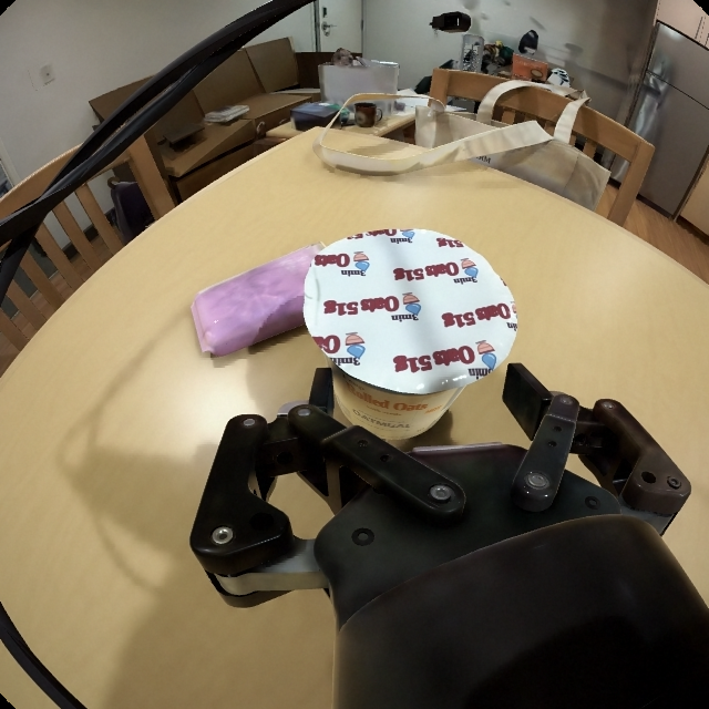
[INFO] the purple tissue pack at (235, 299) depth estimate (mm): 225
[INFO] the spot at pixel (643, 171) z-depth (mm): 415
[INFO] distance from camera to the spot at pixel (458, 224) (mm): 313
